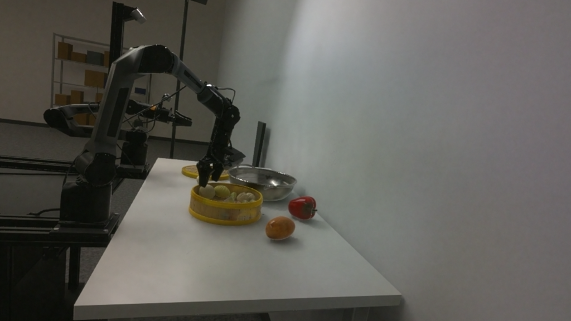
What's the red bell pepper's width, in m? Round it. Answer: Something like 0.09 m.
Which one is farther, camera-wise: the brown potato or the red bell pepper? Answer: The red bell pepper is the more distant one.
What is the distance between the red bell pepper at (306, 212) and the brown potato at (280, 223), measured point to point, in m? Round it. Answer: My estimate is 0.19 m.
